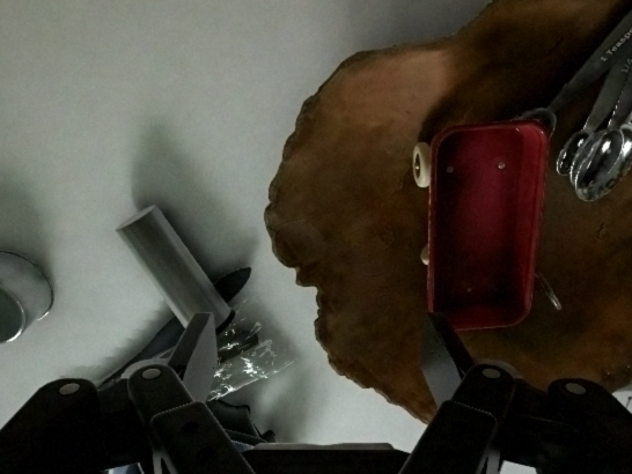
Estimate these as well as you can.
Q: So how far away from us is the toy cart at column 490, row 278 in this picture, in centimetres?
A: 25.0 cm
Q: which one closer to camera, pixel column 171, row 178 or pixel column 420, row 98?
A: pixel column 420, row 98
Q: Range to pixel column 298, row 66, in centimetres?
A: 25.2 cm
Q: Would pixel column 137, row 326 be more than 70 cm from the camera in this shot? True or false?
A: false
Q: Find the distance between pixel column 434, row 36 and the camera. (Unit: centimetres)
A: 24.4 cm
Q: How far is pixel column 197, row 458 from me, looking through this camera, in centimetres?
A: 8.8 cm
